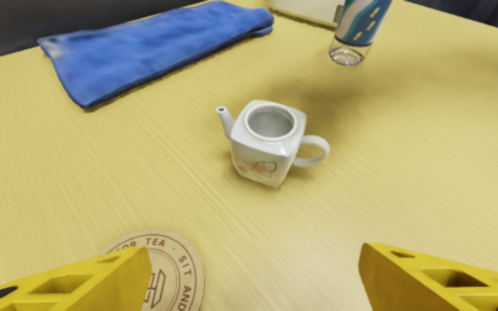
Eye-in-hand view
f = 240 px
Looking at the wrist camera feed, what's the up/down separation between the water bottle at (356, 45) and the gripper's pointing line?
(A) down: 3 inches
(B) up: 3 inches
B
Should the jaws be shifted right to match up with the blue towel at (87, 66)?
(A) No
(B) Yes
A
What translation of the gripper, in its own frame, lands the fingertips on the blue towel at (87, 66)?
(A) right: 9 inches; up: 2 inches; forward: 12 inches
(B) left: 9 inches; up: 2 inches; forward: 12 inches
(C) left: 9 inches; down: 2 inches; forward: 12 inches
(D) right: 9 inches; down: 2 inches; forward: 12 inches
B
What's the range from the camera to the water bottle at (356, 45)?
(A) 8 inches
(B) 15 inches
B
